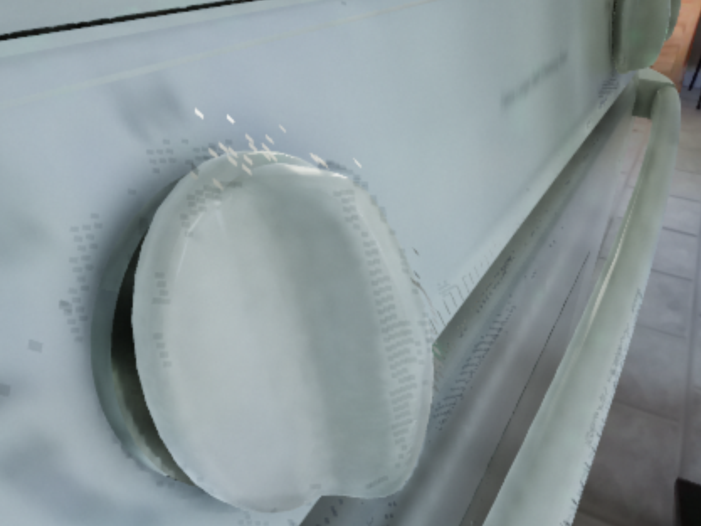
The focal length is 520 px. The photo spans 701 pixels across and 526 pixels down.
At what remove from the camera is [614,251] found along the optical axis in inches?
8.51

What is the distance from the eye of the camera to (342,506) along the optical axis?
0.13 m

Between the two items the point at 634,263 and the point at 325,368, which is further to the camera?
the point at 634,263

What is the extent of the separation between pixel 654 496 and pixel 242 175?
1.12 meters

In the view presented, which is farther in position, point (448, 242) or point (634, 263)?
point (634, 263)

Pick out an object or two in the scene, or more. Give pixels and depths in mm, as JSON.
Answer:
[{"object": "burner knob", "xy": [252, 261], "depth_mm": 67}]

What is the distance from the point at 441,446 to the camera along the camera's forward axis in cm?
17.7

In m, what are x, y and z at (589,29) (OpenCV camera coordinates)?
(0.125, -0.121, 0.259)

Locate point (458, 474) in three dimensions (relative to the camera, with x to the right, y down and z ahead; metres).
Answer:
(0.048, 0.093, 0.218)

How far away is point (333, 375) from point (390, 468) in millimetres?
19

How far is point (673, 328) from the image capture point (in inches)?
50.21

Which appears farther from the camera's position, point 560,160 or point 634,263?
point 560,160

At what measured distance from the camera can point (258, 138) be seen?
0.294ft

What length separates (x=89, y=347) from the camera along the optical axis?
0.232 ft

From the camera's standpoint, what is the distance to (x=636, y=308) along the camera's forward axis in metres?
0.18

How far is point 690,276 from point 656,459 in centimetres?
75.9

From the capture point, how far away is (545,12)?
0.20 metres

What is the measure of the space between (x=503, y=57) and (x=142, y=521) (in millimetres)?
162
